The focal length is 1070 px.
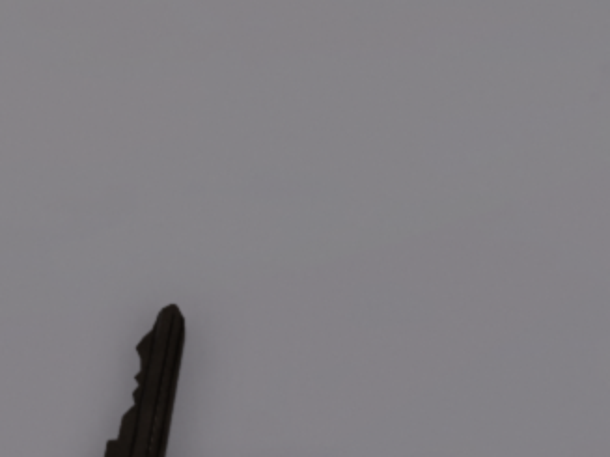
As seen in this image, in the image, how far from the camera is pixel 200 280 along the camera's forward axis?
17.0 centimetres

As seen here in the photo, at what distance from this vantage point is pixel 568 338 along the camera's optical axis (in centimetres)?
17.2

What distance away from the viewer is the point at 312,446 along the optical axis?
16.0 cm

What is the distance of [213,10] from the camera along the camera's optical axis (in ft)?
0.63

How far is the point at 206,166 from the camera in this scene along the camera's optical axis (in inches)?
7.03

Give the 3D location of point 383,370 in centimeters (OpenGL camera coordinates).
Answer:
(1.2, -2.2, -16.7)

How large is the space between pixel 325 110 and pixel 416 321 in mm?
40

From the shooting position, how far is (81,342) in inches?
6.42

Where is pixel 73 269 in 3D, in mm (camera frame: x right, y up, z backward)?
(-37, -7, -168)

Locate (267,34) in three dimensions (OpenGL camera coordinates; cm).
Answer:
(-0.7, 3.4, -19.1)

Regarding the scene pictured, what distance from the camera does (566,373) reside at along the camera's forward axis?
6.68 inches

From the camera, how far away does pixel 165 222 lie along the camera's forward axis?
17.3 centimetres

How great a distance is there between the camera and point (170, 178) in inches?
6.97
